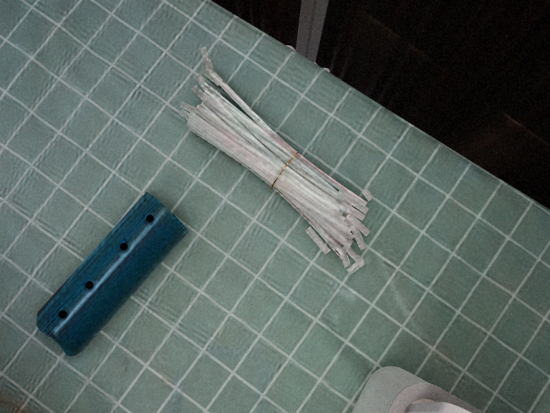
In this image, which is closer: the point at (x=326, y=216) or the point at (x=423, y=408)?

The point at (x=423, y=408)

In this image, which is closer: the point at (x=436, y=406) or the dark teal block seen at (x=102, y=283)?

The point at (x=436, y=406)

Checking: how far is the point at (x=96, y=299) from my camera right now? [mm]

633 millimetres

